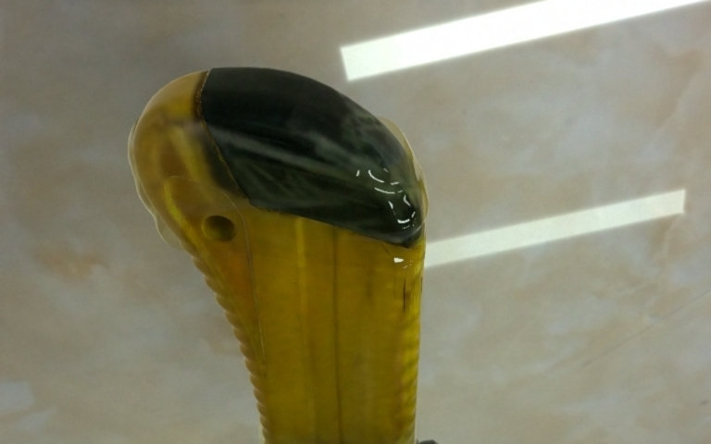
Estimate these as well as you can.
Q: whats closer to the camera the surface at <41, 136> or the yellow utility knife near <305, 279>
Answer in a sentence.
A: The surface at <41, 136> and the yellow utility knife near <305, 279> differ in depth, and the closer of them is the yellow utility knife near <305, 279>.
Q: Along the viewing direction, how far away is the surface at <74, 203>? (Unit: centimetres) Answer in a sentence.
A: Seen from the camera, the surface at <74, 203> lies at a depth of 17 cm.
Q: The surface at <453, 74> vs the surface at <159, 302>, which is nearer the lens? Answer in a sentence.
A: Between the surface at <453, 74> and the surface at <159, 302>, the one more in the foreground is the surface at <453, 74>.
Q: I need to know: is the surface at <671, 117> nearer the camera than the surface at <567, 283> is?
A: yes
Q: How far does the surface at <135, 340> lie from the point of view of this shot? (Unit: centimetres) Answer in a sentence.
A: Measured from the camera, the surface at <135, 340> is 20 cm away.
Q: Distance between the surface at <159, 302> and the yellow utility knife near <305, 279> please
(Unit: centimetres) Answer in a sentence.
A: As the crow flies, the surface at <159, 302> to the yellow utility knife near <305, 279> is 11 cm.
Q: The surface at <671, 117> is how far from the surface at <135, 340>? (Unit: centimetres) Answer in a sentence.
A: The surface at <671, 117> lies at a distance from the surface at <135, 340> of about 14 cm.
